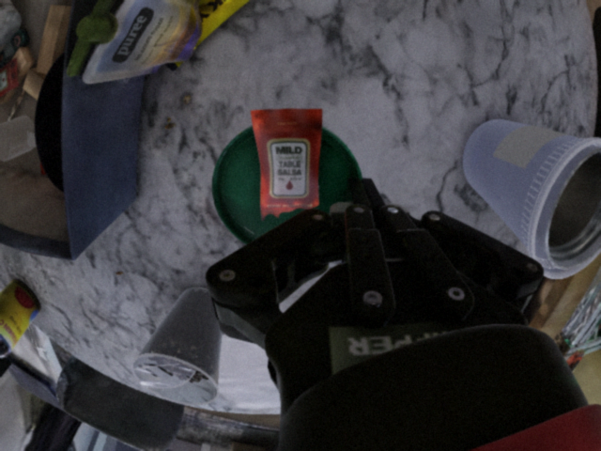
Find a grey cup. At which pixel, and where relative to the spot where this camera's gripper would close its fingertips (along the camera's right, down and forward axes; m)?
[192, 359], offset (-0.134, 0.144, 0.078)

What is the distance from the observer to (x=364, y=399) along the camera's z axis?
41mm

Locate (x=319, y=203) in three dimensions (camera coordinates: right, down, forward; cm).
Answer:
(1.1, -1.3, 17.4)

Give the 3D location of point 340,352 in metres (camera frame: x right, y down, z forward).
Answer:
(0.010, 0.031, 0.069)

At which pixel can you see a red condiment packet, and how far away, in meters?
(294, 152), 0.150 meters

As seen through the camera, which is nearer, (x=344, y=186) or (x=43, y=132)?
(x=344, y=186)

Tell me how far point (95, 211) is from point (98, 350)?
394 millimetres

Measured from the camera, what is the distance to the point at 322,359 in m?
0.068

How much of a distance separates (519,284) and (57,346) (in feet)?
5.367

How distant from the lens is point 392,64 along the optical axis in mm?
232

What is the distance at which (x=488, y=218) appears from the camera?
30.3cm

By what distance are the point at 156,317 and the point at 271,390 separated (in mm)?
230

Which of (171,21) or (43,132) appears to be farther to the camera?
(43,132)

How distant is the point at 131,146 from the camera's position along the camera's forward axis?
25.2 cm

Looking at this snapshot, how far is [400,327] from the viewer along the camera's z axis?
0.247ft

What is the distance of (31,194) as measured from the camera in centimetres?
24.5

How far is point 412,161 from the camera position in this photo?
27.5 cm

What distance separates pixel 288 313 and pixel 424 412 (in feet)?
0.169

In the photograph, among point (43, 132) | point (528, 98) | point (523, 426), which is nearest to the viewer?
point (523, 426)
